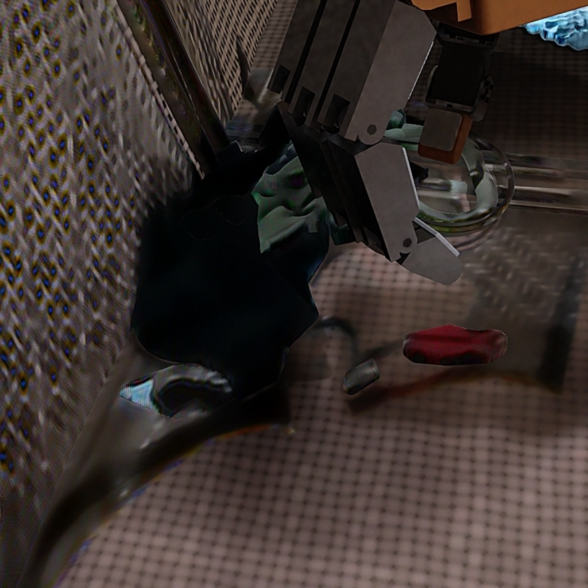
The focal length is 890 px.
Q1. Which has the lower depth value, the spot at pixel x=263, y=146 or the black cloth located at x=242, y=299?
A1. The black cloth located at x=242, y=299

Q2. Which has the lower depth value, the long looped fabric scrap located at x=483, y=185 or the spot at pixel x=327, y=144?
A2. The spot at pixel x=327, y=144

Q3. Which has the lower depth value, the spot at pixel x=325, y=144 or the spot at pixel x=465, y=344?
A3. The spot at pixel x=325, y=144

